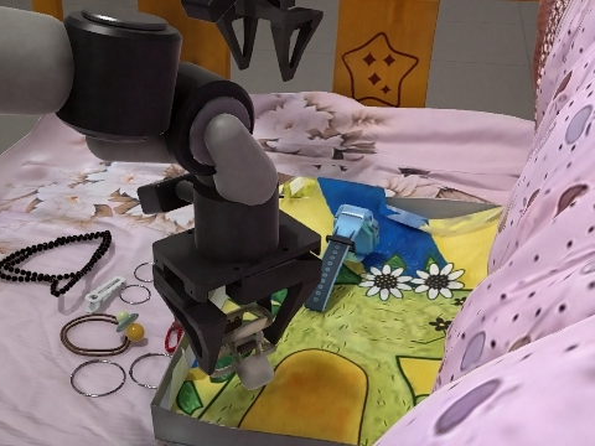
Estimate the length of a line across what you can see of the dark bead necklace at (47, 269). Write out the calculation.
Real size: about 9.9 cm
Edge pixels: (12, 281), (106, 252)
Size in pixels = sqrt((106 - 12)^2 + (281 - 252)^2) = 98 px
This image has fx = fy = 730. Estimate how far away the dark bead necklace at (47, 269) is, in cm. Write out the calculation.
Distance = focal length * real size / size in pixels = 730 * 9.9 / 98 = 73.7 cm
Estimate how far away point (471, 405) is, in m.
0.174
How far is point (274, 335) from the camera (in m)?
0.555
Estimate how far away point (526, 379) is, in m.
0.165
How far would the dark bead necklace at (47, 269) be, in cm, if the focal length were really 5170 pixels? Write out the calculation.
Distance = focal length * real size / size in pixels = 5170 * 9.9 / 98 = 522.3 cm
